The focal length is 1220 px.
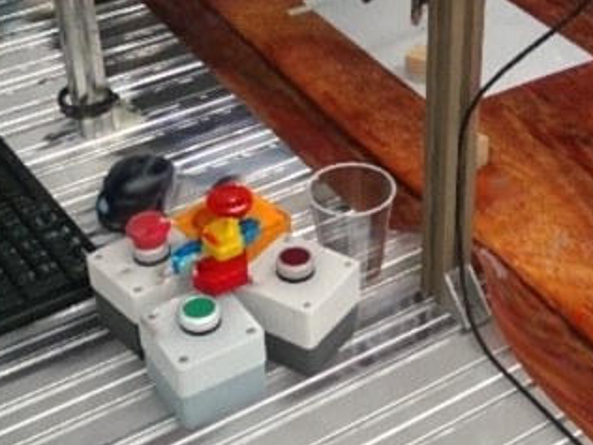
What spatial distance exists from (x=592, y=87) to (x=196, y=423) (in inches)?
23.67

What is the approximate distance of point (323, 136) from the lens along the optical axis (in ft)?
4.013

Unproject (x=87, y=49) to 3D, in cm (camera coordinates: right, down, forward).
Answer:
(-19.9, -16.6, 119.1)

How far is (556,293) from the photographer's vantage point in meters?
1.017

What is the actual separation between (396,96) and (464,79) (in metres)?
0.373

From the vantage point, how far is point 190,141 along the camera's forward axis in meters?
1.226

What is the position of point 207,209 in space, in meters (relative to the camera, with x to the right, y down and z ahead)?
(-0.073, -0.011, 1.028)

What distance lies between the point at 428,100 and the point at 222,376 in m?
0.255

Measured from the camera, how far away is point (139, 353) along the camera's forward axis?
97.9 centimetres

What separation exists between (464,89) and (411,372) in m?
0.224

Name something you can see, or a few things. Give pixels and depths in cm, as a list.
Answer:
- grey box [184, 361]: 89.1 cm
- clear plastic cup [338, 192]: 104.6 cm
- computer mouse [124, 188]: 111.3 cm

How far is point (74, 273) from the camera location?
1038 millimetres

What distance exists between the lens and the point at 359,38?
4.526ft

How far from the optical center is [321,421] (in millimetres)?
920

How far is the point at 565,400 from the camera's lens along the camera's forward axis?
36.24 inches
